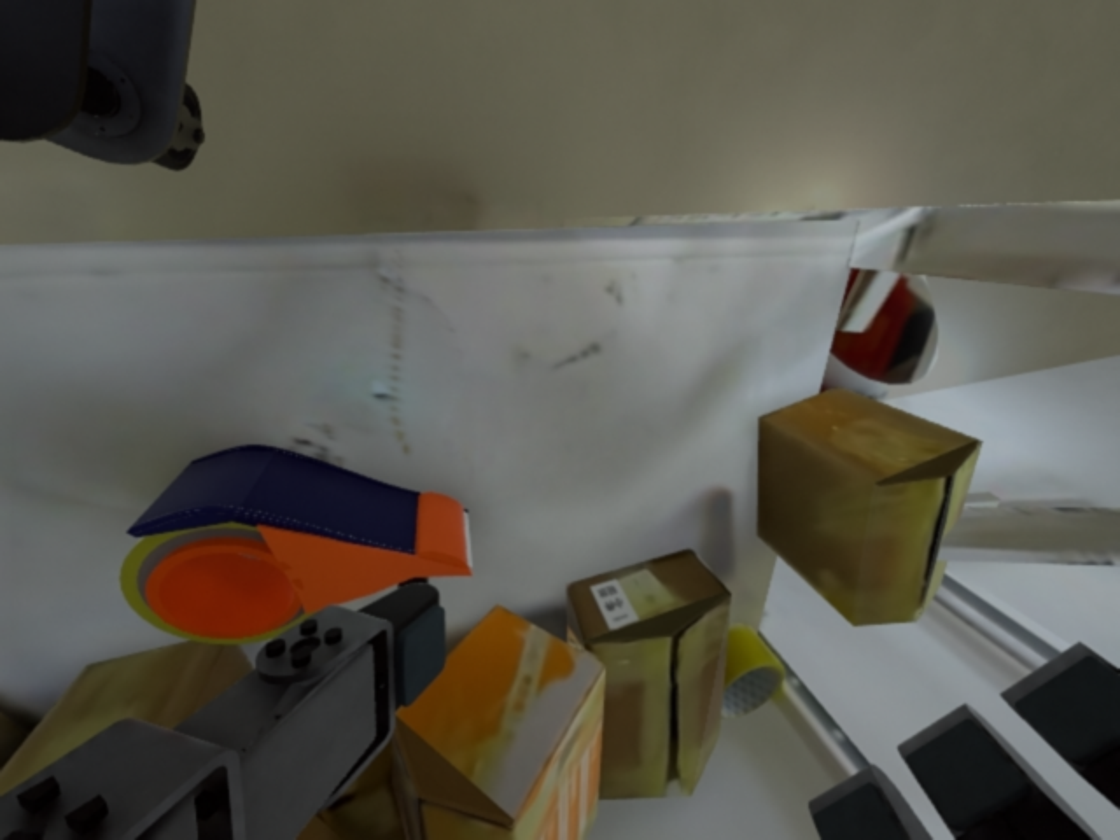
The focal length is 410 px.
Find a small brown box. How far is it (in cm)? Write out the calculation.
Location: (818, 489)
Edges: (821, 596), (878, 402)
Apparent size = sqrt((878 - 821)^2 + (596 - 402)^2) = 202 px
Actual size ≈ 16.4 cm
Distance from the camera = focal length * actual size / apparent size = 410 * 16.4 / 202 = 33.3 cm
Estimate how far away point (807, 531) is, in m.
0.34
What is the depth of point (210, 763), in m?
0.07
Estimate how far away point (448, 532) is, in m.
0.26
